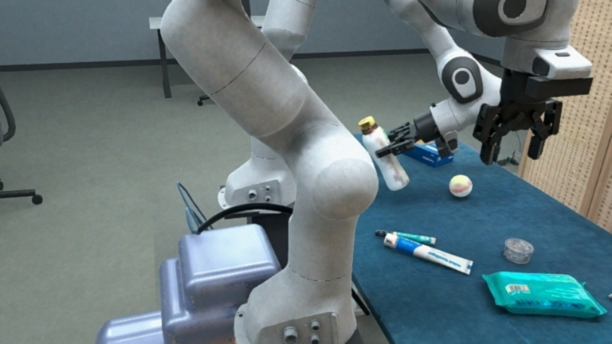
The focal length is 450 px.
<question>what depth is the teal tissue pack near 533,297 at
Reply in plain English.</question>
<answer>The camera is 860 millimetres from the teal tissue pack near 533,297.</answer>
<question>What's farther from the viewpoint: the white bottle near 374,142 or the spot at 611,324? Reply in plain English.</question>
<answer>That's the white bottle near 374,142.</answer>
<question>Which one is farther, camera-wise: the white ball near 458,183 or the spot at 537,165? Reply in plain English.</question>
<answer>It would be the spot at 537,165.</answer>
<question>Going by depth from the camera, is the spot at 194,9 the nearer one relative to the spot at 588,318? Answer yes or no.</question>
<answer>yes</answer>
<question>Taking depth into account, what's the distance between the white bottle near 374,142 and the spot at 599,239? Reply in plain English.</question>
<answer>About 608 millimetres, straight-line.</answer>
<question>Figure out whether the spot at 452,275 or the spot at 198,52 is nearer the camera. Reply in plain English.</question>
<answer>The spot at 198,52.</answer>
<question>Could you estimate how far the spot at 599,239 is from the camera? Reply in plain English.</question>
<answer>The depth is 1118 millimetres.</answer>
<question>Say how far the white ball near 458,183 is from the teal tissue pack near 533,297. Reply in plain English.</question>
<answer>The distance is about 463 millimetres.</answer>
